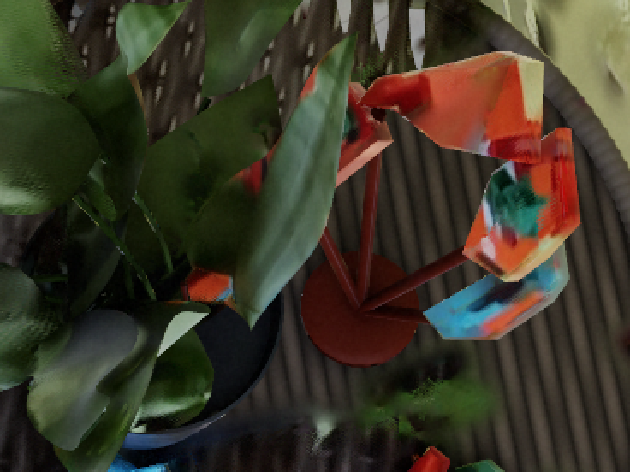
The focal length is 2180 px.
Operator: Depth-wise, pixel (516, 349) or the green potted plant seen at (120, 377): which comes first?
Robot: Should be the green potted plant seen at (120, 377).
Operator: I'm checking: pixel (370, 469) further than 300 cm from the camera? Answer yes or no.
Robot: no
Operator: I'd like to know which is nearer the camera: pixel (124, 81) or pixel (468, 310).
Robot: Pixel (124, 81) is in front.
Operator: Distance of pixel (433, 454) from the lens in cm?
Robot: Roughly 126 cm.
